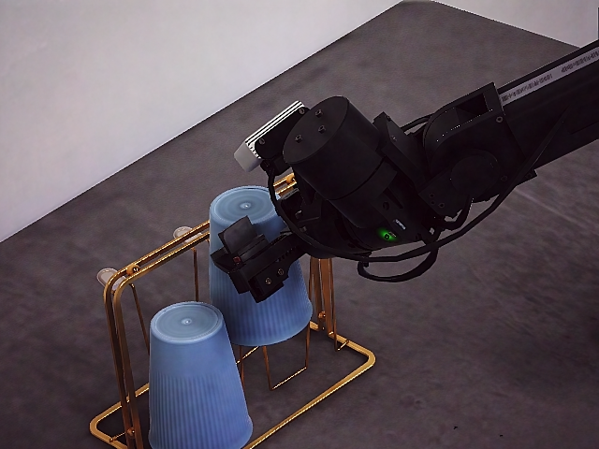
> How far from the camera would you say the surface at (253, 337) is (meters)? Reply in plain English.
In this image, the depth of the surface at (253, 337) is roughly 1.51 metres.
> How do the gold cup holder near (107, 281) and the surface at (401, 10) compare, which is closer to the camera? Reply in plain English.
Looking at the gold cup holder near (107, 281) and the surface at (401, 10), the camera sits closer to the gold cup holder near (107, 281).
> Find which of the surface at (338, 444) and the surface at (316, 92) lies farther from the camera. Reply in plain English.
Of the pair the surface at (338, 444) and the surface at (316, 92), the one farther out is the surface at (316, 92).
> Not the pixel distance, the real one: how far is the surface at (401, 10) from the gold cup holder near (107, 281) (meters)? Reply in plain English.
The distance separating the surface at (401, 10) and the gold cup holder near (107, 281) is roughly 0.80 metres.
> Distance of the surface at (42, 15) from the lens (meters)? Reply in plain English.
The distance between the lens and the surface at (42, 15) is 1.81 metres.
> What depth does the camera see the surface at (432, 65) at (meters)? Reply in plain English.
The distance between the lens and the surface at (432, 65) is 2.12 metres.
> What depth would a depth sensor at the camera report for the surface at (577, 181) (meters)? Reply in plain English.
The estimated depth of the surface at (577, 181) from the camera is 1.90 metres.
